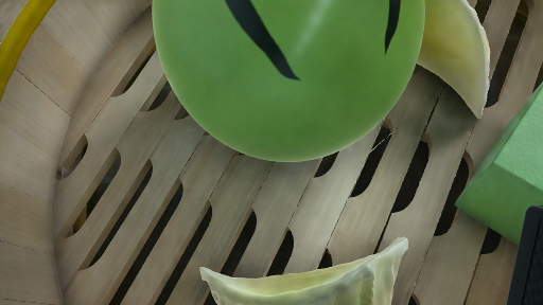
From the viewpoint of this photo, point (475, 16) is 0.132 metres away.
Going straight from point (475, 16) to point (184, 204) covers 0.109 metres.
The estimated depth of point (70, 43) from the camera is 0.156 metres.
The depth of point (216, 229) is 0.142 metres.
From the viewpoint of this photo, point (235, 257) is 0.163 metres away.
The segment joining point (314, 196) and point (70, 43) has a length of 0.101 metres.
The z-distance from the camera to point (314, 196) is 0.143 metres.
